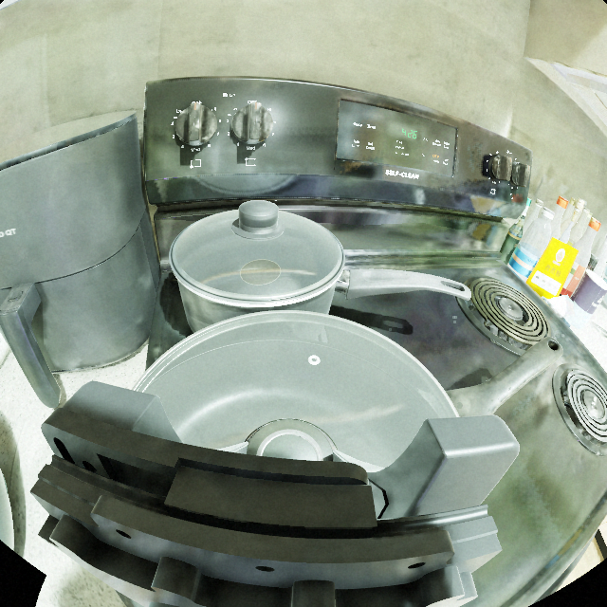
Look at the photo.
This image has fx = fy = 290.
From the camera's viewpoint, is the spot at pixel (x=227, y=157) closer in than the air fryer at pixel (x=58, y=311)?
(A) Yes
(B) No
B
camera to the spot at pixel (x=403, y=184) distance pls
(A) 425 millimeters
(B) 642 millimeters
A
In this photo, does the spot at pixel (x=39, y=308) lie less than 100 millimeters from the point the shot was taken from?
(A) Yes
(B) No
B
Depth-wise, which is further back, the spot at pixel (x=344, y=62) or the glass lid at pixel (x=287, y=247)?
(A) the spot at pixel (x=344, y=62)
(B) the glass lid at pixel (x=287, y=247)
A
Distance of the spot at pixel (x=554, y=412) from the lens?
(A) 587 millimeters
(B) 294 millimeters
B
